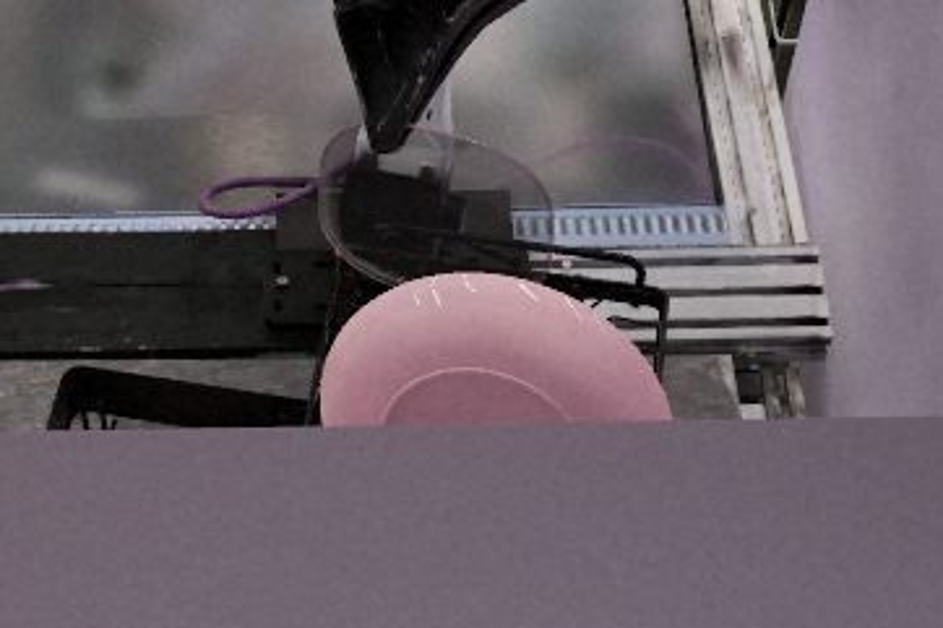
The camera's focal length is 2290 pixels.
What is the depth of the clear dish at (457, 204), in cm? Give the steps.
True size ≈ 14.0 cm
Endpoints: (318, 204), (552, 204)
Apparent size = 552 - 318 = 234 px
Depth = focal length * true size / apparent size = 2290 * 14.0 / 234 = 137.0 cm
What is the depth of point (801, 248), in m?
1.738
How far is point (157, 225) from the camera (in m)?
1.755
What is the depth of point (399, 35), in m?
1.239
